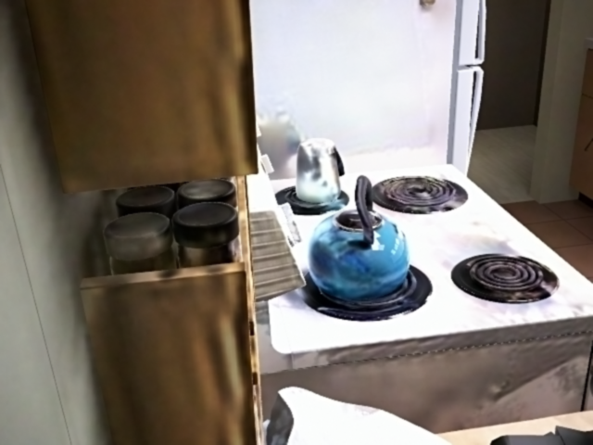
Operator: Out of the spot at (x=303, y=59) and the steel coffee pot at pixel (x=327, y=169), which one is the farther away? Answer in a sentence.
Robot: As for the spot at (x=303, y=59) and the steel coffee pot at pixel (x=327, y=169), the farther away is the spot at (x=303, y=59).
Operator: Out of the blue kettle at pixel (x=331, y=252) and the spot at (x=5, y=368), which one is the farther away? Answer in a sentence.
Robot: As for the blue kettle at pixel (x=331, y=252) and the spot at (x=5, y=368), the farther away is the blue kettle at pixel (x=331, y=252).
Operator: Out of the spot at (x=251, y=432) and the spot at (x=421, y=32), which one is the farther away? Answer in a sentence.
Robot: As for the spot at (x=251, y=432) and the spot at (x=421, y=32), the farther away is the spot at (x=421, y=32).
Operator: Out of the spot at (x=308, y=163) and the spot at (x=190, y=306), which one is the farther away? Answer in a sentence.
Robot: As for the spot at (x=308, y=163) and the spot at (x=190, y=306), the farther away is the spot at (x=308, y=163).
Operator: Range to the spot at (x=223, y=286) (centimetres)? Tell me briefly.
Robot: The camera depth at the spot at (x=223, y=286) is 36.0 centimeters.
